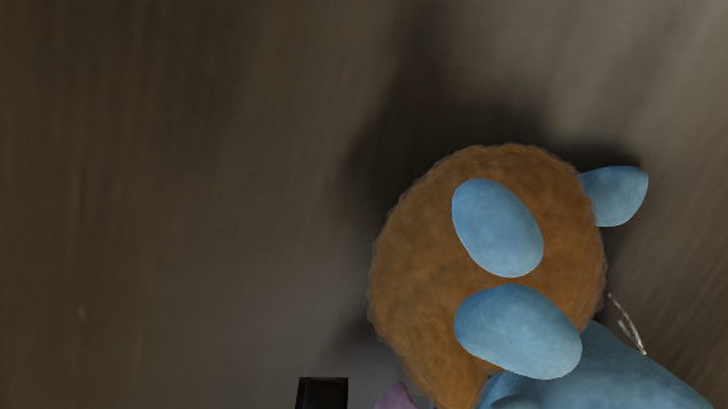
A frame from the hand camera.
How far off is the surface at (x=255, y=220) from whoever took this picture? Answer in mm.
It's about 214mm away.
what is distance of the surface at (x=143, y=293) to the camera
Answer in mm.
About 228mm from the camera.
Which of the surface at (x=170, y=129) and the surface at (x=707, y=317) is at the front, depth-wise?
Looks like the surface at (x=170, y=129).
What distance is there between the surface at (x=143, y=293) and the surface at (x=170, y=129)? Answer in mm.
Best guess: 44mm.
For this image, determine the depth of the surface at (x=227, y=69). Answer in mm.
191mm from the camera.
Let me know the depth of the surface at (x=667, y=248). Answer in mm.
It's 218mm away.
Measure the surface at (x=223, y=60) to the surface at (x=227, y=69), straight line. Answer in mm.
Roughly 2mm.
